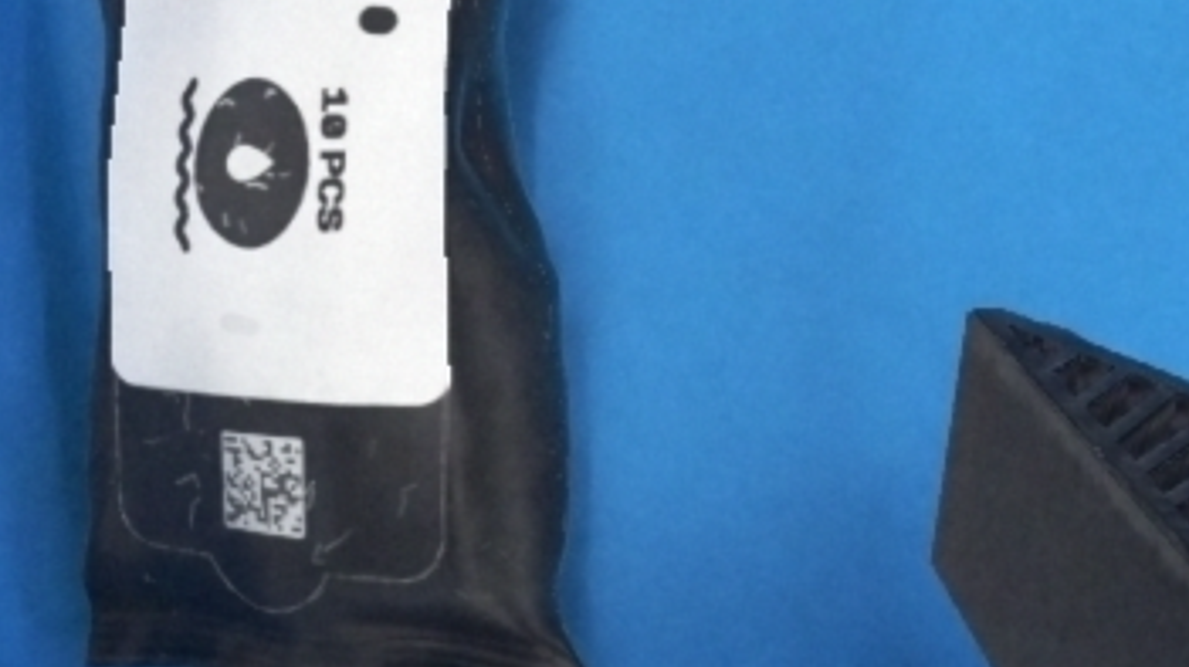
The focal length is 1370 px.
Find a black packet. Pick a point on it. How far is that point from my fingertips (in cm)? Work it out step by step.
Where the fingertips would meet: at (448, 349), depth ≈ 13.7 cm
Black packet: at (408, 306), depth ≈ 18.2 cm
Forward = object depth - fingertip depth = 18.2 - 13.7 = 4.5 cm
Right of the fingertips ≈ -0.5 cm
Down from the fingertips ≈ 0.0 cm
Distance = sqrt(forward^2 + right^2 + down^2) = sqrt(4.5^2 + (-0.5)^2 + 0.0^2) = 4.5 cm
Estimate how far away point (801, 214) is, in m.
0.223
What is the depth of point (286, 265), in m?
0.185
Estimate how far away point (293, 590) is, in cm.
18.9
